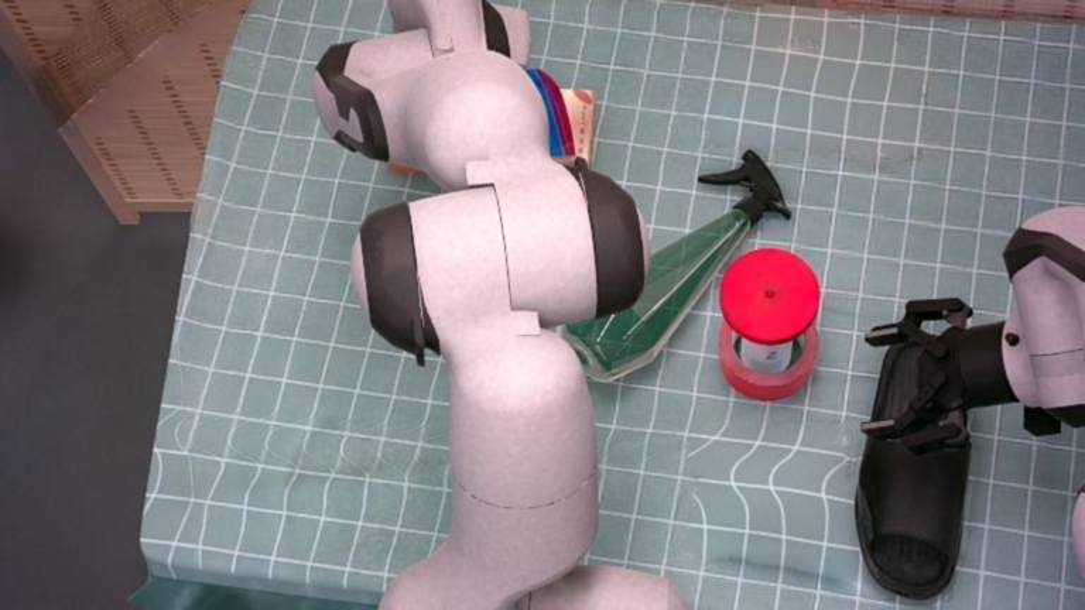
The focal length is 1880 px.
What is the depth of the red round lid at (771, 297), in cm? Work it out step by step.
True size ≈ 9.7 cm
Opposite edges: (719, 297), (820, 297)
Size in the image = 820 − 719 = 101 px
Distance = focal length × true size ÷ size in the image = 1880 × 9.7 ÷ 101 = 180.6 cm
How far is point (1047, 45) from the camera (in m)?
2.081
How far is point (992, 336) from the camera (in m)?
1.687
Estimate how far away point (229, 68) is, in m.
2.148
